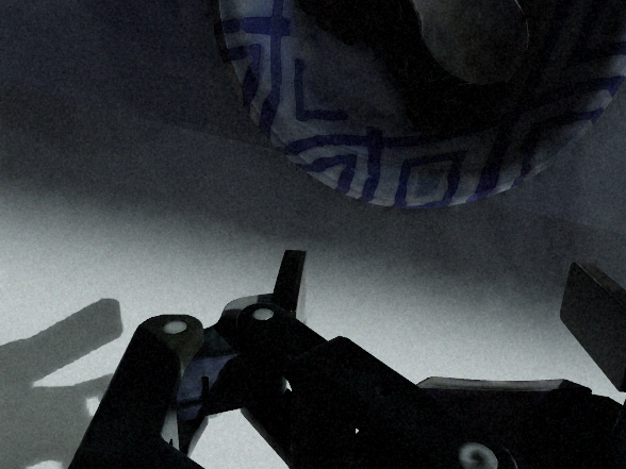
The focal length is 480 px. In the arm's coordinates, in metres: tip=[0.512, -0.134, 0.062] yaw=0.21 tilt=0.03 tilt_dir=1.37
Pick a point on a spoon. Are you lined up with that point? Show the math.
Spoon: at (462, 6)
Going straight down, the gripper lands at: (405, 218)
Gap right in the image ~ 0.013 m
Gap up in the image ~ 0.090 m
Image right, in the arm's axes = (cos(yaw), sin(yaw)) = (cos(0.21), sin(0.21)) = (0.978, 0.208)
Image up, in the arm's axes = (-sin(yaw), cos(yaw)) = (-0.208, 0.978)
Move = gap right * image right + gap up * image up = 0.013 * (0.978, 0.208) + 0.090 * (-0.208, 0.978) = (-0.006, 0.091) m
New position = tip + move = (0.512, -0.134) + (-0.006, 0.091) = (0.506, -0.043) m
Distance to move = sqrt((-0.006)**2 + 0.091**2) = 0.091 m
Lined up (within 0.02 m)? 0.091 >= 0.02, so no
